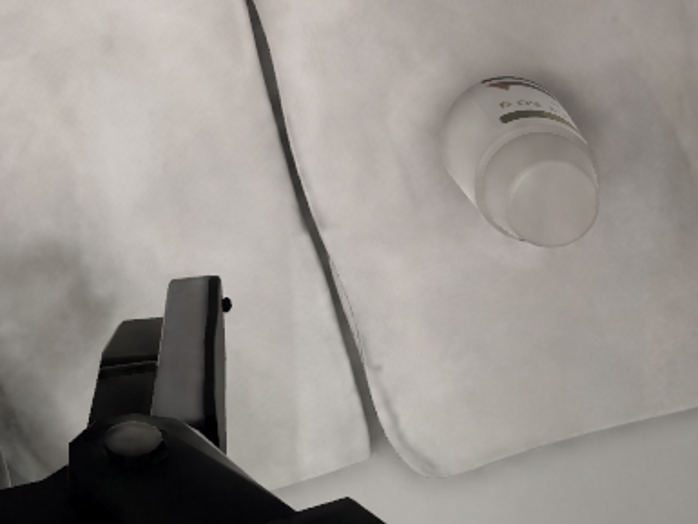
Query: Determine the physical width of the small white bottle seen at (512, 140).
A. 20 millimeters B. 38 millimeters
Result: B.
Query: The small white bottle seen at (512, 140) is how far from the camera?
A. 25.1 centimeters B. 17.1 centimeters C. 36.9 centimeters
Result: C.
